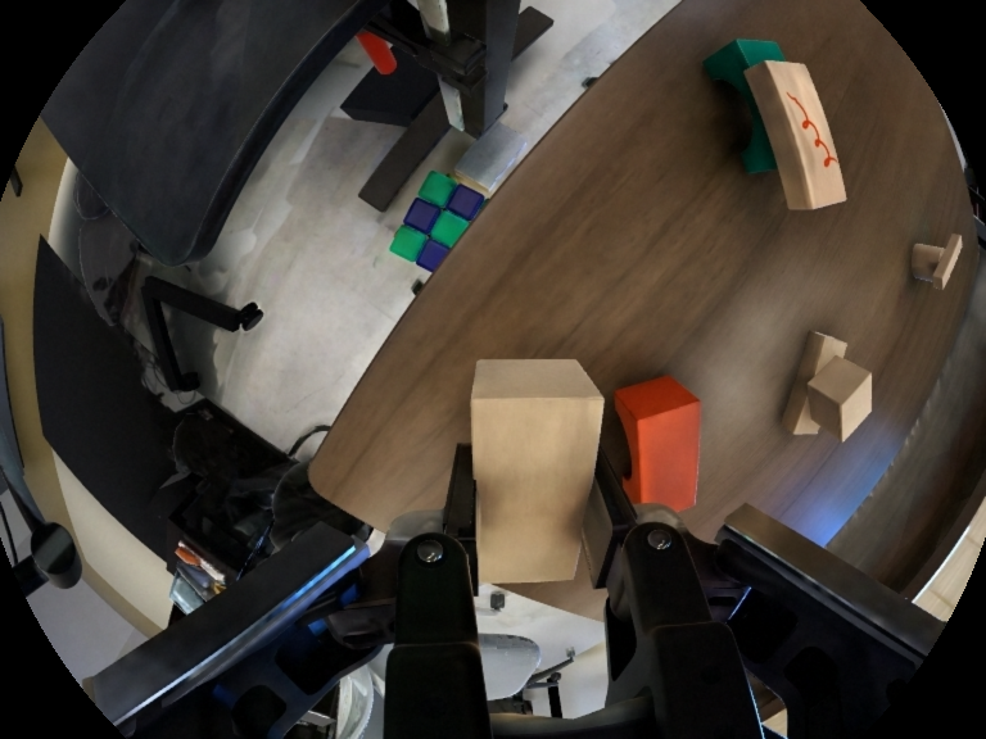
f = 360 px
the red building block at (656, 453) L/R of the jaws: right
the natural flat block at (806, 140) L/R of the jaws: right
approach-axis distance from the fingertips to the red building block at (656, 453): 3 cm
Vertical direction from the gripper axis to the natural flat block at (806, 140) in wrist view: up
